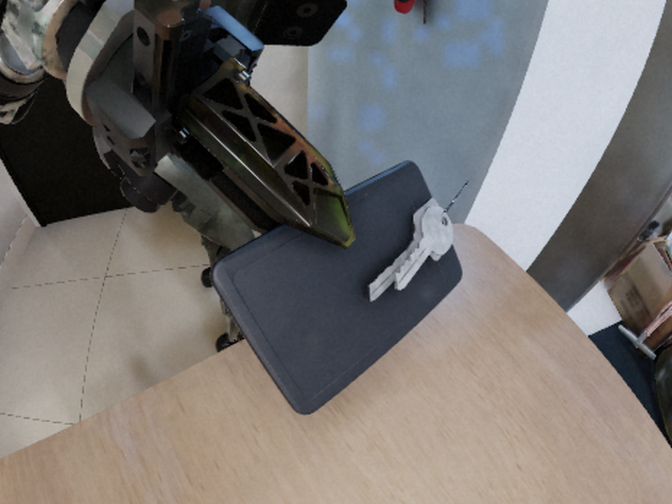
Depth reading at the badge holder at 286,285?
Answer: Somewhere near 0.110 m.
Give me the depth of the sack at 669,360.
Answer: The sack at 669,360 sits about 0.820 m away.
How far is the point at 606,202 from me, looking through this camera?
Answer: Approximately 0.399 m.
Find the depth of the point at 246,182.
Answer: Close to 0.099 m.
Camera distance of the point at 243,195?
Answer: Close to 0.112 m.
Estimate the camera's range to the point at 395,55.
Answer: Roughly 0.349 m.
is the point at 669,176 behind the point at 236,156 depth-wise
(Y/N)
Answer: Y
